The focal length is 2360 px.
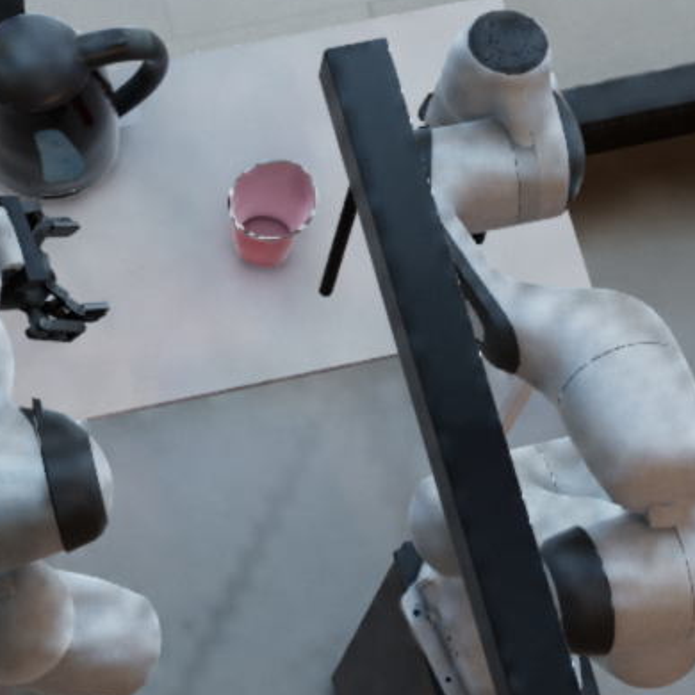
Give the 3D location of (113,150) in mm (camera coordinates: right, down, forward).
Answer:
(-258, -217, 2593)

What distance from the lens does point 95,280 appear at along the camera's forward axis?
258.8 cm

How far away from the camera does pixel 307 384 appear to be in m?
3.357

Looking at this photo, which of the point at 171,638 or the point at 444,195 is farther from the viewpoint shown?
the point at 171,638

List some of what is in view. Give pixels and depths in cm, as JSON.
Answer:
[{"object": "black kettle", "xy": [27, 114], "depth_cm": 243.3}, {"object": "red cup", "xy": [269, 218], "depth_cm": 263.5}]

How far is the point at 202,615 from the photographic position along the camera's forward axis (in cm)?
322.8

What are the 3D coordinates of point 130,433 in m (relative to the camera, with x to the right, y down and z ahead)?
(-0.304, 0.121, 3.302)

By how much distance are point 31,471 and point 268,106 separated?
99.9 centimetres

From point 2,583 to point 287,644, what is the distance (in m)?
1.450

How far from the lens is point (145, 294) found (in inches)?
101.93

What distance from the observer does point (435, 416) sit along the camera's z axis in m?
1.368

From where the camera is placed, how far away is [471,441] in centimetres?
136.5

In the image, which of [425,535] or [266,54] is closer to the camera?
[425,535]

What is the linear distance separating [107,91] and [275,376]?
35.8 cm

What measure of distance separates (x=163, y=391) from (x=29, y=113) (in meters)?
0.340

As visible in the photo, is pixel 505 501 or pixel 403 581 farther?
pixel 403 581

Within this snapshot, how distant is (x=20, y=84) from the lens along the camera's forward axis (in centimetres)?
242.0

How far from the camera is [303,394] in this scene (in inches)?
131.92
